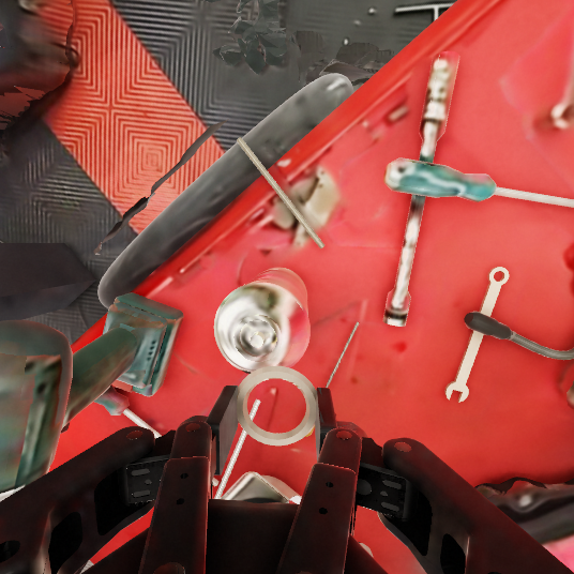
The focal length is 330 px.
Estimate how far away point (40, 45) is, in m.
0.764
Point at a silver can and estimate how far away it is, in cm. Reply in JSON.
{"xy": [263, 303], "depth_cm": 21.0}
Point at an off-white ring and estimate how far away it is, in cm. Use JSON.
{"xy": [269, 371], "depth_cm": 15.5}
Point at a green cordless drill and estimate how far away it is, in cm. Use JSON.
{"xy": [6, 423], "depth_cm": 17.6}
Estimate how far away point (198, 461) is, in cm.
9.4
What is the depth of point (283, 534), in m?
0.079
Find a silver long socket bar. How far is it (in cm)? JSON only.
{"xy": [440, 64], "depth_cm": 29.5}
